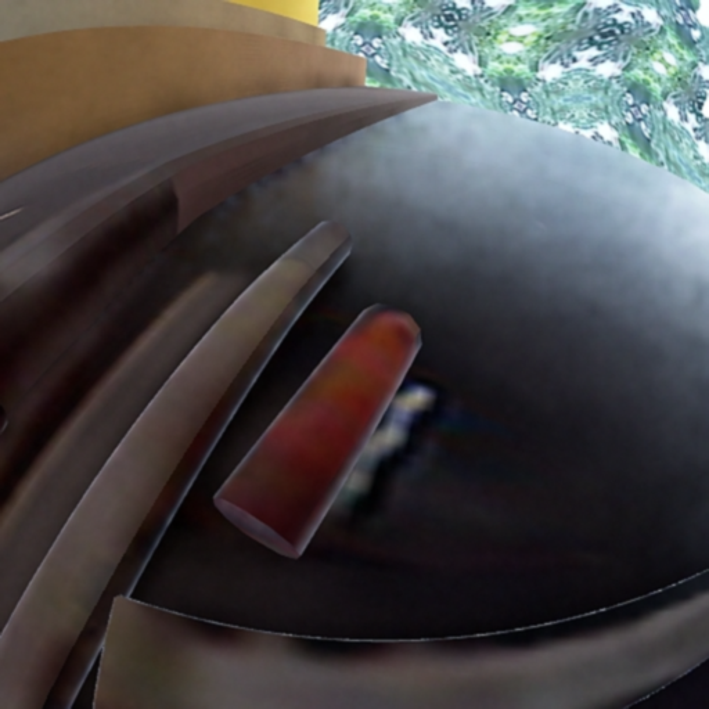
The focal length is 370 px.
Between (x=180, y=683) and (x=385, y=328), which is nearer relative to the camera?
(x=180, y=683)

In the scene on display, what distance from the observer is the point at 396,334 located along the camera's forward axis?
11.8cm

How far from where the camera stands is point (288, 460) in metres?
0.081

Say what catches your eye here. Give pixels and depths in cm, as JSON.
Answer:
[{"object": "brown cane", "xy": [74, 579], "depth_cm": 5.4}]

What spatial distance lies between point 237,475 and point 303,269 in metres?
0.095

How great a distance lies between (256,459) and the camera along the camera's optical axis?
82mm

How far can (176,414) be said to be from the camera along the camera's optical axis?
91mm

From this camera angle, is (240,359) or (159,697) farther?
(240,359)

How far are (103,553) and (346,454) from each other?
0.215 ft

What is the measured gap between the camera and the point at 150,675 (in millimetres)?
38

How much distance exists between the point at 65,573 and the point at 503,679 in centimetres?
9.4

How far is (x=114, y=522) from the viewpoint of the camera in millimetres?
67

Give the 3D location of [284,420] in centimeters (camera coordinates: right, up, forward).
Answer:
(-1.8, -1.7, 9.1)

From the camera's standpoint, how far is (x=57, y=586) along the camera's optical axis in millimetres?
51

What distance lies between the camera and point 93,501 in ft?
0.224

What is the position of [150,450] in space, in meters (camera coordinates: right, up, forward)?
(-0.052, -0.025, 0.082)

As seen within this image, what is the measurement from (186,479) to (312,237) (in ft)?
0.401
